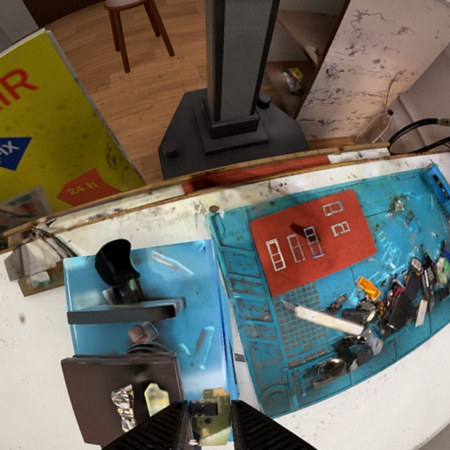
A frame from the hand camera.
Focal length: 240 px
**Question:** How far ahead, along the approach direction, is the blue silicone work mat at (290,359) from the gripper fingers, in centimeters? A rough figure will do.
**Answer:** 17 centimeters forward.

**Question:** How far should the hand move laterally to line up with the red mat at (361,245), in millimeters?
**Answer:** About 217 millimeters right.

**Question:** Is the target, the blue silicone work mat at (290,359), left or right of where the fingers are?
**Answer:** Right, judging by the image.

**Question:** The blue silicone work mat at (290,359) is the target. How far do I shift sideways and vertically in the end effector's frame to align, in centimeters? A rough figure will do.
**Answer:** You'd move 11 centimeters right and 12 centimeters down.

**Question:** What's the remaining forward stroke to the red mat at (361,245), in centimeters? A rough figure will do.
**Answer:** 22 centimeters from the fingertips.

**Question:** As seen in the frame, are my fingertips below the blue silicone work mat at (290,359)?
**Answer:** Yes.

